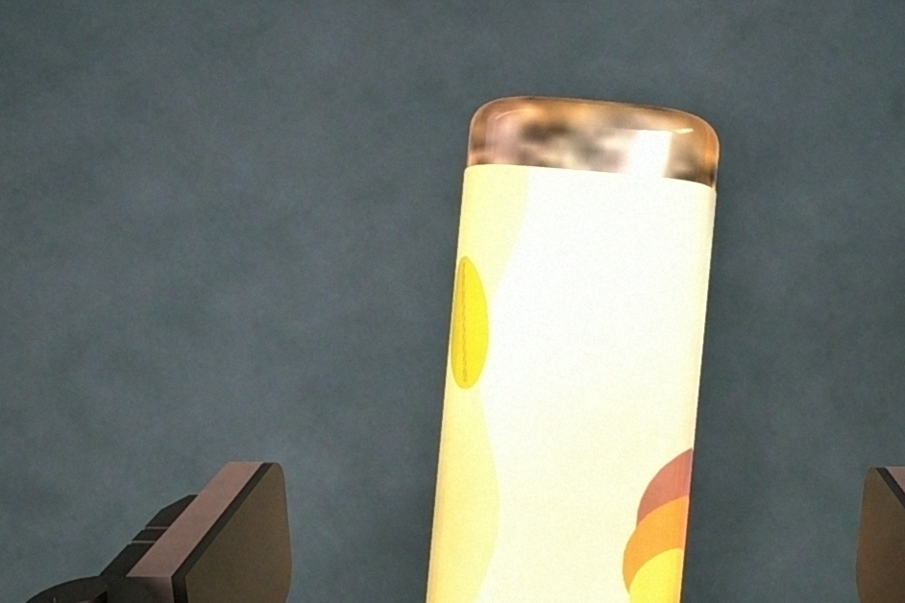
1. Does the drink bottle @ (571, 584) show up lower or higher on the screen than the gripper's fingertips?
In the frame, the drink bottle @ (571, 584) appears lower than the gripper's fingertips.
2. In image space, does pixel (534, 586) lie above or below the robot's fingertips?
Pixel (534, 586) appears below the robot's fingertips in the shot.
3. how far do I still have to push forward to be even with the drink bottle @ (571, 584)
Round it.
The drink bottle @ (571, 584) is 0.05m ahead.
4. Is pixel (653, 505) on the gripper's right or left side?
Right, I think.
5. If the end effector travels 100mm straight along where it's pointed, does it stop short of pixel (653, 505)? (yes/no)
no
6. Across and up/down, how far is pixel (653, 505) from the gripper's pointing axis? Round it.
Move 0.02m right and 0.03m down.
